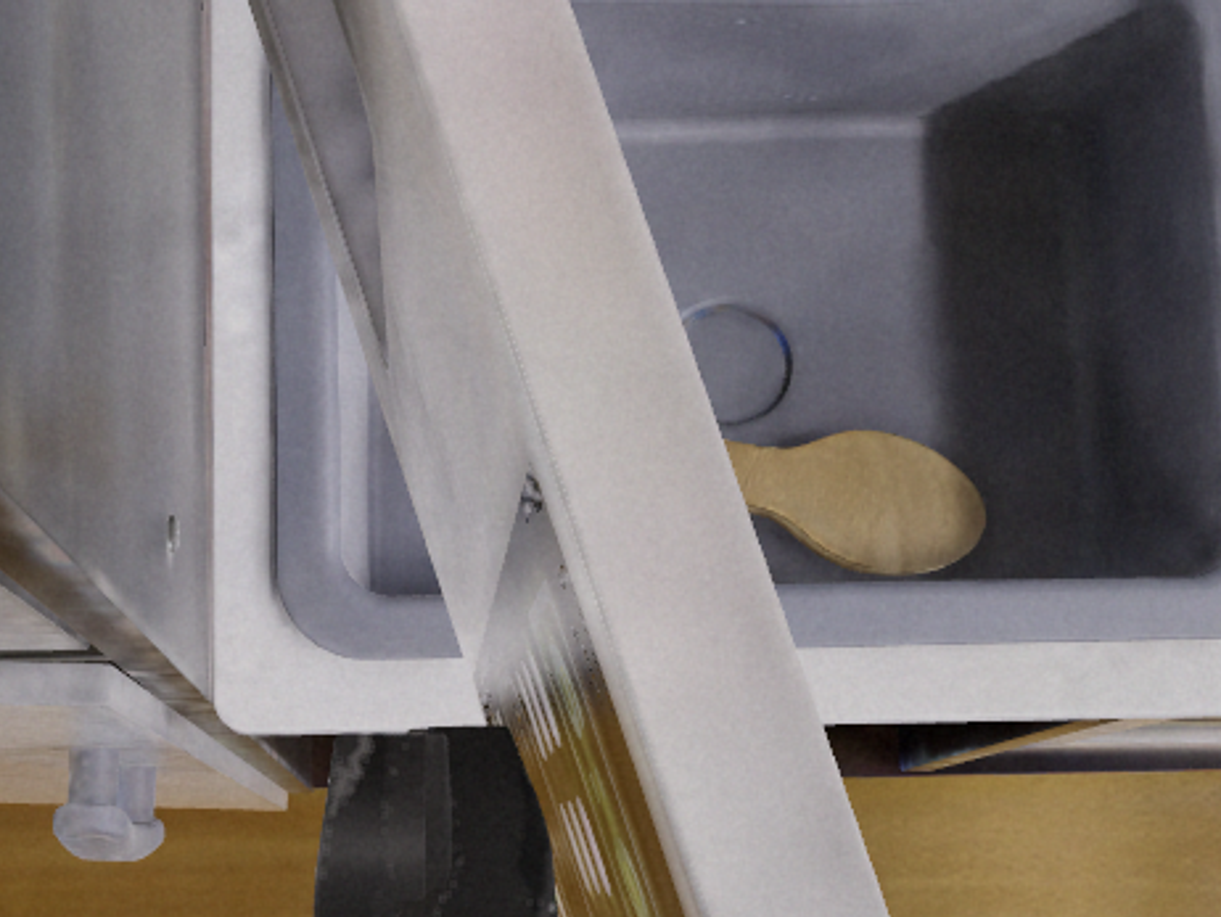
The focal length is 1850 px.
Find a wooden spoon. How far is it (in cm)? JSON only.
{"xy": [926, 516], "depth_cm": 52.5}
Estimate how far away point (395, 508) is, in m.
0.533
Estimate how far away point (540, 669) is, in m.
0.144
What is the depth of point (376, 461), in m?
0.534
